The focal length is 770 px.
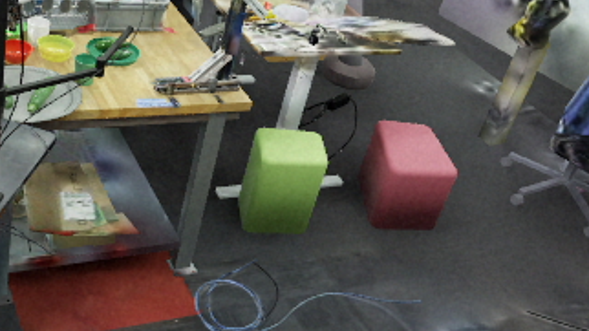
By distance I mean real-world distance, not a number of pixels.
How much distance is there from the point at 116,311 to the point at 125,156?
764 mm

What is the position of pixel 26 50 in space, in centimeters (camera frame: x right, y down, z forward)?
(-86.9, -37.3, 242.8)

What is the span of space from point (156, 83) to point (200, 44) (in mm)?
438

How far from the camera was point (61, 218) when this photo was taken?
102.12 inches

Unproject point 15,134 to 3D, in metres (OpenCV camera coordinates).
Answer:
(-0.756, -0.084, 2.035)

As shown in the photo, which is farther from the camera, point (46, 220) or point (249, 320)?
point (249, 320)

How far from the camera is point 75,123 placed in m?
2.318

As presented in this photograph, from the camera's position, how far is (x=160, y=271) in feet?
9.508

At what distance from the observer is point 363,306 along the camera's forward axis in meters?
3.042

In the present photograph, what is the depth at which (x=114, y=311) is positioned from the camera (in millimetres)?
2672

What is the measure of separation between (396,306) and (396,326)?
11.3cm

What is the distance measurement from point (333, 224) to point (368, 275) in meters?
0.325

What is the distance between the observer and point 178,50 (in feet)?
9.068

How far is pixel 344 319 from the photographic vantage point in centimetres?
295.5

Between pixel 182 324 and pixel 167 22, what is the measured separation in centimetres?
113.7

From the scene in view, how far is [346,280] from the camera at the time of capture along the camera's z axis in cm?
314.2

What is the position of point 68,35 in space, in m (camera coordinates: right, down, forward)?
(-0.796, -0.457, 2.648)

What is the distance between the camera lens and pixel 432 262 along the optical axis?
11.130 ft

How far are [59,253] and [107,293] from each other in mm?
235
